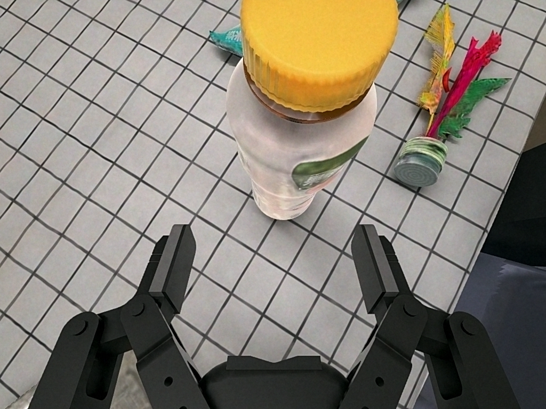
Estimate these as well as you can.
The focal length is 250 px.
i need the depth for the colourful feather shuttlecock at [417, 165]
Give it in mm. Roughly 232 millimeters from the viewpoint.
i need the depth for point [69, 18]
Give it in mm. Roughly 334 millimeters from the viewpoint.
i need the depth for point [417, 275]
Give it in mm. Roughly 253 millimeters from the viewpoint.
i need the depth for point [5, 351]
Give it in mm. Roughly 255 millimeters from the viewpoint.
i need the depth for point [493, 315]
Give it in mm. Roughly 376 millimeters from the viewpoint.
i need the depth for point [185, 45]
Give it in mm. Roughly 318 millimeters from the viewpoint.
